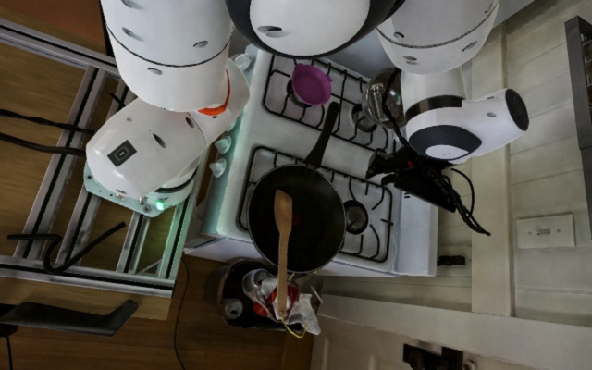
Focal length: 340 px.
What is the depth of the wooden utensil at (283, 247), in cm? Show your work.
True size ≈ 29.5 cm
Opposite edges: (283, 191), (283, 316)
Apparent size = 316 - 191 = 125 px
Distance from the camera = focal length × true size / apparent size = 340 × 29.5 / 125 = 80.2 cm
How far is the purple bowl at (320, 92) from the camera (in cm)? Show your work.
True size ≈ 12.0 cm
Opposite edges: (291, 79), (331, 90)
Apparent size = √((331 - 291)² + (90 - 79)²) = 41 px
Distance from the camera = focal length × true size / apparent size = 340 × 12.0 / 41 = 99.5 cm
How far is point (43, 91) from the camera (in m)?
0.757
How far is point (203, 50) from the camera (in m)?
0.288
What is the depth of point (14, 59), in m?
0.747
